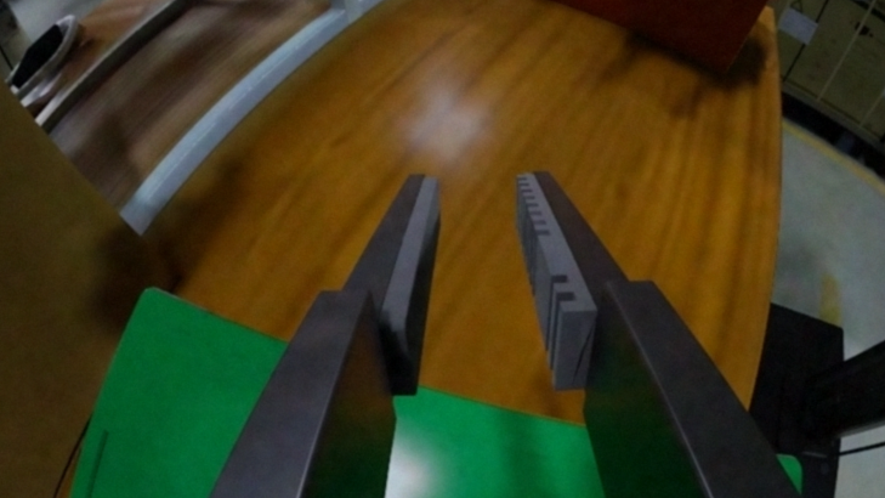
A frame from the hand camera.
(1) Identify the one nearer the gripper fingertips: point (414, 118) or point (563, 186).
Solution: point (563, 186)
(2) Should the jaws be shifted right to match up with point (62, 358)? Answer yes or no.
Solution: no
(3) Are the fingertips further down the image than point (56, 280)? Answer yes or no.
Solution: no
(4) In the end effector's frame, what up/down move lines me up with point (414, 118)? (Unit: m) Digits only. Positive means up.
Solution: -0.027
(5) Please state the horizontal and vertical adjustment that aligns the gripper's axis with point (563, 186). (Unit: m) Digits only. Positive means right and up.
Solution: (0.072, -0.073)
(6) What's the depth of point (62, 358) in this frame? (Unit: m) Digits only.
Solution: 0.201
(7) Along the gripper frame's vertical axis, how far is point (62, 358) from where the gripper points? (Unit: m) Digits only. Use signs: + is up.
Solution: -0.122
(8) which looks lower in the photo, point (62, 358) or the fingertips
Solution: point (62, 358)
